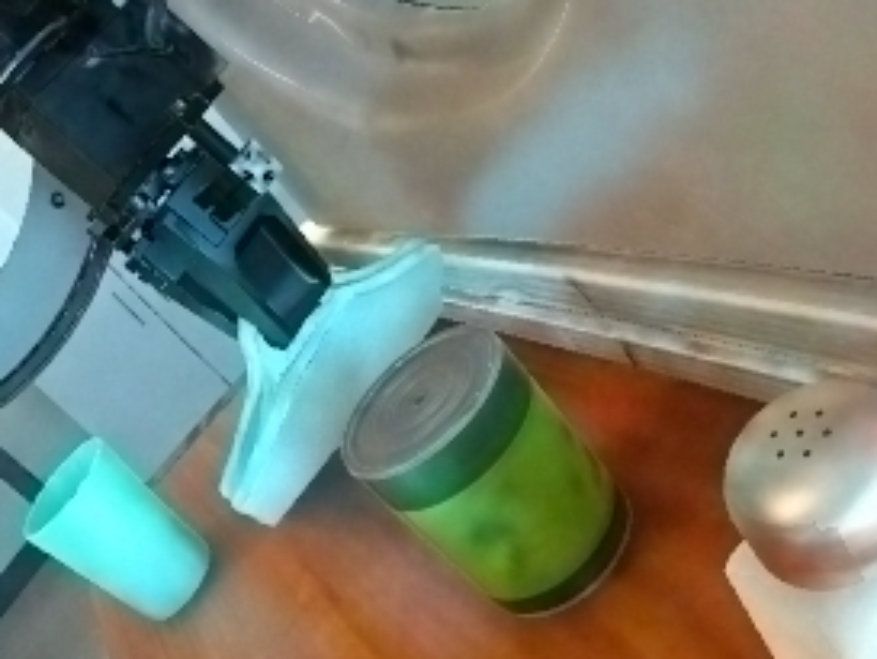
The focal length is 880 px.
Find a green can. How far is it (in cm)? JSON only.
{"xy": [441, 454], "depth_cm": 17.8}
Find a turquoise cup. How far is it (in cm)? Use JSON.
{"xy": [97, 515], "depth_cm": 29.2}
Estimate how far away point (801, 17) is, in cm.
12.1
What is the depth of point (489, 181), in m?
0.24
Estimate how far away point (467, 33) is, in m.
0.24
